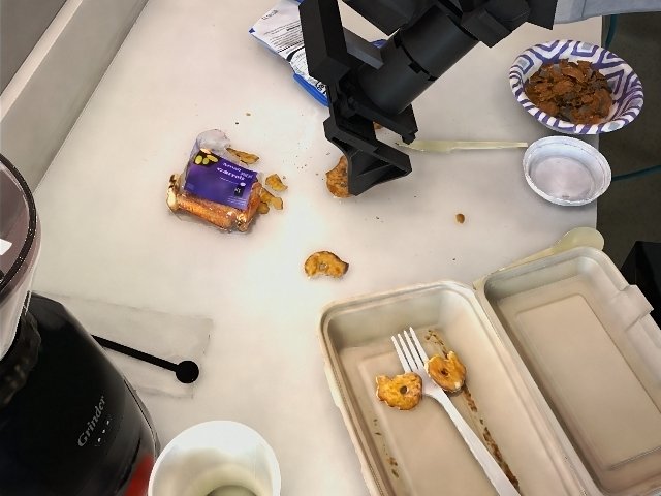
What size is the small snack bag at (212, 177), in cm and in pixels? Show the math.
Actual size ≈ 8.2 cm
Opposite edges: (183, 170), (261, 190)
Apparent size = √((261 − 183)² + (190 − 170)²) = 81 px
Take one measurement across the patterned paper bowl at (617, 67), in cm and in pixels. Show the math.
Actual size ≈ 15.0 cm
Opposite edges: (511, 86), (642, 86)
Apparent size = 642 − 511 = 131 px
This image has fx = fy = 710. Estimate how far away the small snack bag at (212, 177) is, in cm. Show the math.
Depth = focal length × actual size ÷ apparent size = 710 × 8.2 ÷ 81 = 71.9 cm
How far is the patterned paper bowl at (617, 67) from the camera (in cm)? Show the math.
Depth = focal length × actual size ÷ apparent size = 710 × 15.0 ÷ 131 = 81.3 cm
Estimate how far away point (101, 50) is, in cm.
84.5
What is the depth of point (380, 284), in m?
0.706
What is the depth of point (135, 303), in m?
0.688
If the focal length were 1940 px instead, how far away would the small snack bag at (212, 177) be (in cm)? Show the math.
Depth = focal length × actual size ÷ apparent size = 1940 × 8.2 ÷ 81 = 196.4 cm
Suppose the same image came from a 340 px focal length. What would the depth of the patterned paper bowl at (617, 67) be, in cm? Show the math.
Depth = focal length × actual size ÷ apparent size = 340 × 15.0 ÷ 131 = 38.9 cm
